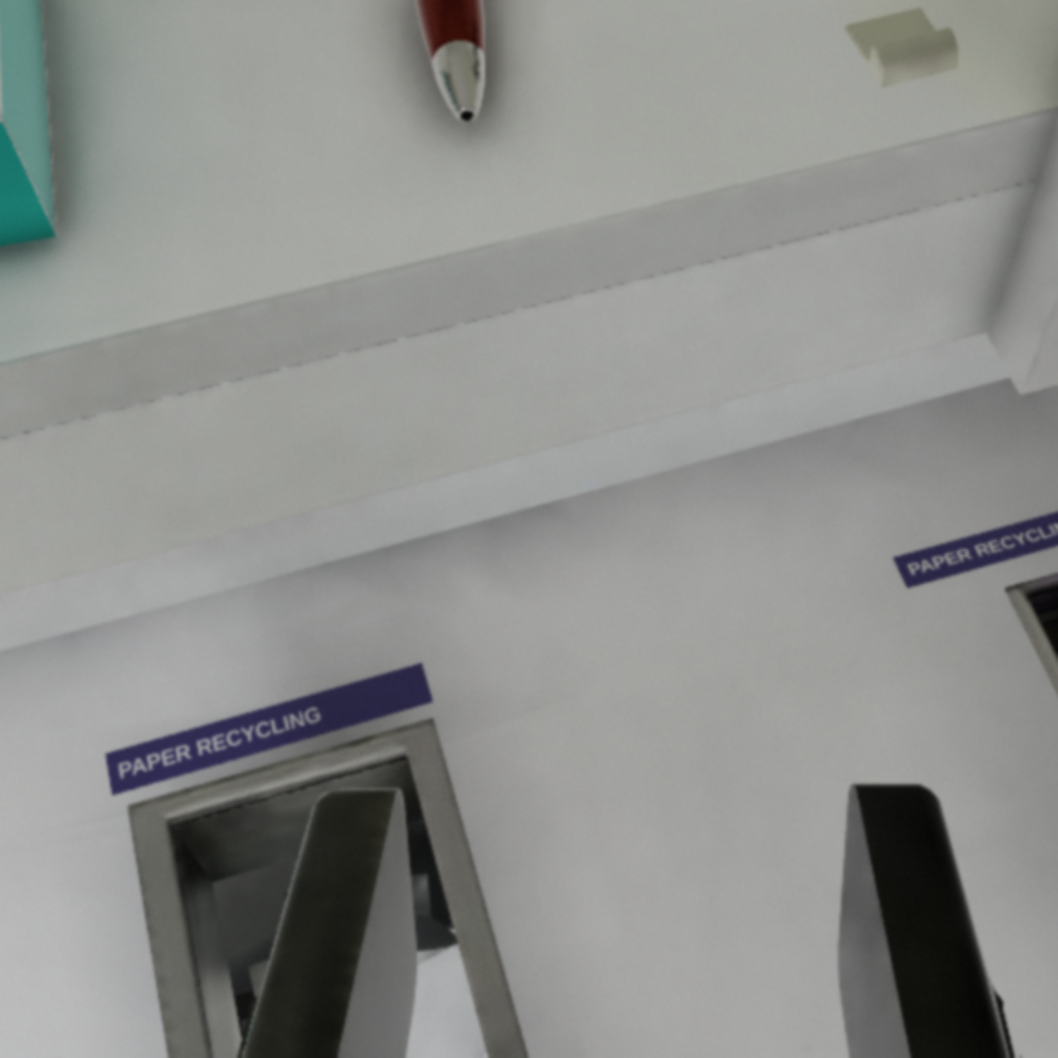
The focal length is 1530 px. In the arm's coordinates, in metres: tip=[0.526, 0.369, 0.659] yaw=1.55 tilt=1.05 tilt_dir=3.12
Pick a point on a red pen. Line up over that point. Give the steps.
Red pen: at (450, 45)
Going straight down, the gripper lands: below the picture
Error right in the picture ~ -0.034 m
Error up in the picture ~ 0.188 m
Picture right, in the arm's axes = (cos(yaw), sin(yaw)) = (cos(1.55), sin(1.55)) = (0.021, 1.000)
Picture up, in the arm's axes = (-sin(yaw), cos(yaw)) = (-1.000, 0.021)
Move = error right * picture right + error up * picture up = -0.034 * (0.021, 1.000) + 0.188 * (-1.000, 0.021) = (-0.189, -0.030) m
New position = tip + move = (0.526, 0.369) + (-0.189, -0.030) = (0.337, 0.339) m
Distance to move = sqrt((-0.189)**2 + (-0.030)**2) = 0.191 m
Lined up to begin with (within 0.02 m)? 0.191 >= 0.02, so no
